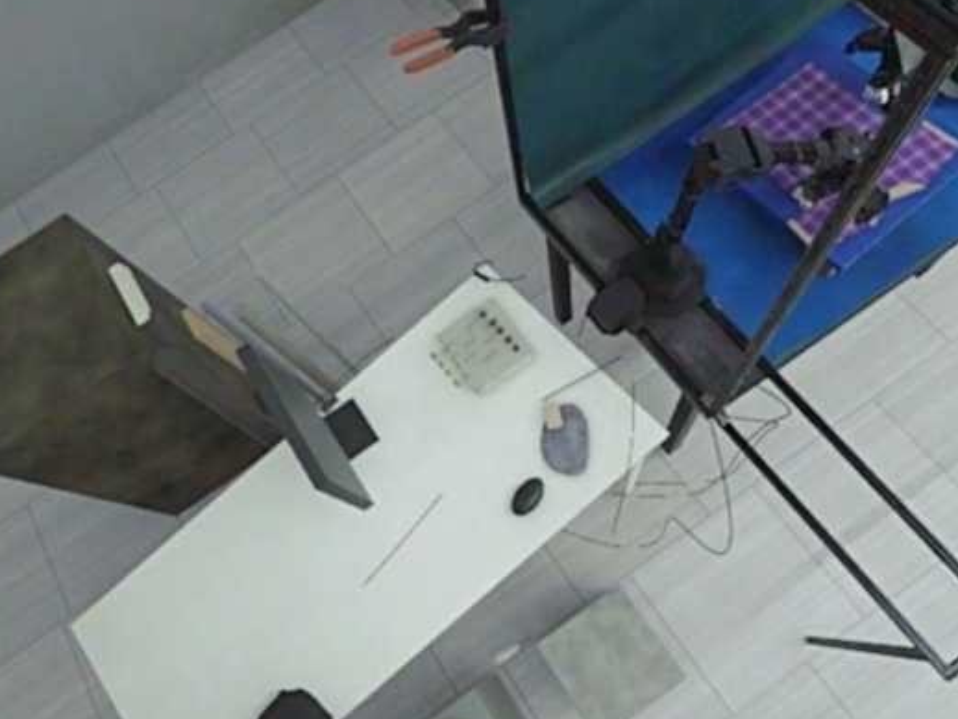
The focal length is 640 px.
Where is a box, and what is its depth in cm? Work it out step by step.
Position in the image: (483, 342)
Opposite edges: (456, 365), (515, 325)
Size in the image = √((515 - 456)² + (365 - 325)²) = 71 px
True size ≈ 17.7 cm
Distance from the camera = focal length · true size / size in the image = 640 · 17.7 / 71 = 159.5 cm
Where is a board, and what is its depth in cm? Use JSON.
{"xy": [857, 244], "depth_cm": 142.8}
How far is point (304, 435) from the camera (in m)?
1.20
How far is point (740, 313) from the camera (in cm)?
151.6
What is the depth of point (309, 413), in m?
1.38
